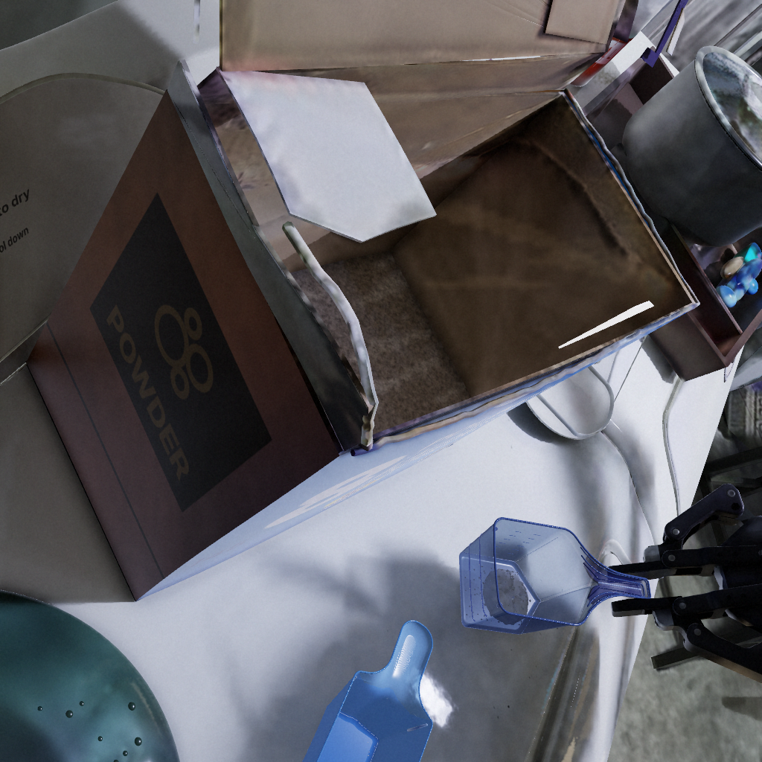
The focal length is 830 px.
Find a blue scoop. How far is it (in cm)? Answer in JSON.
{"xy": [379, 702], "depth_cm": 51.4}
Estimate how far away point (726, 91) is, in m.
0.847
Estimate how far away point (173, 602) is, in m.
0.497
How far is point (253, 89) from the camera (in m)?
0.316
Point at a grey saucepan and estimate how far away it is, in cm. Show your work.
Position in the image: (673, 129)
Edges: (652, 96), (735, 242)
Apparent size = sqrt((735 - 652)^2 + (242 - 96)^2) = 168 px
Real size ≈ 18.4 cm
Distance = focal length * real size / apparent size = 830 * 18.4 / 168 = 90.9 cm
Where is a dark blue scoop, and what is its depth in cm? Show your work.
Position in the image: (530, 594)
Edges: (459, 569), (651, 594)
Apparent size = sqrt((651 - 459)^2 + (594 - 569)^2) = 194 px
Real size ≈ 13.5 cm
Distance = focal length * real size / apparent size = 830 * 13.5 / 194 = 57.8 cm
